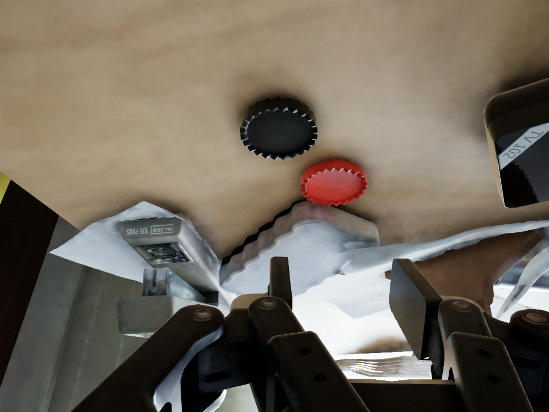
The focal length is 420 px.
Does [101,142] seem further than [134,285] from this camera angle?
No

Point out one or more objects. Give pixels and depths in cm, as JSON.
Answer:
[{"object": "red disc", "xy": [314, 185], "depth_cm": 20.8}, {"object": "black disc", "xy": [277, 135], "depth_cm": 17.7}]

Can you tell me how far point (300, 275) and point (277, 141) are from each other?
0.114m

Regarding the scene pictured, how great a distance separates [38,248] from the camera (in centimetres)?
107.8

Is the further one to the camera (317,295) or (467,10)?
(317,295)

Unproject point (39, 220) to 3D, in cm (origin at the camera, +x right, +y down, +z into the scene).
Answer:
(-62.7, 3.9, 113.0)

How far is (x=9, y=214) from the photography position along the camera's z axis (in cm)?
117.9

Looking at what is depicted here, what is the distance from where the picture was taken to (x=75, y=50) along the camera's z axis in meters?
0.148

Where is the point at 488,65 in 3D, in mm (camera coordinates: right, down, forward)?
(77, -50, 152)

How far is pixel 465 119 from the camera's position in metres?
0.175

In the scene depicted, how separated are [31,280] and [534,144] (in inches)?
44.48

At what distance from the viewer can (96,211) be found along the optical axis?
0.241 m

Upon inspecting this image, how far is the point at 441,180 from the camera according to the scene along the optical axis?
211 millimetres

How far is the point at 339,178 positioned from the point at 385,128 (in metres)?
0.034

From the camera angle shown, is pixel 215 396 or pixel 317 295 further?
pixel 317 295

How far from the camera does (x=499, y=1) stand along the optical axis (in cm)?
13.1

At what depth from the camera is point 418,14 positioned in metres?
0.135

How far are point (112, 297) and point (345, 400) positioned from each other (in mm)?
934
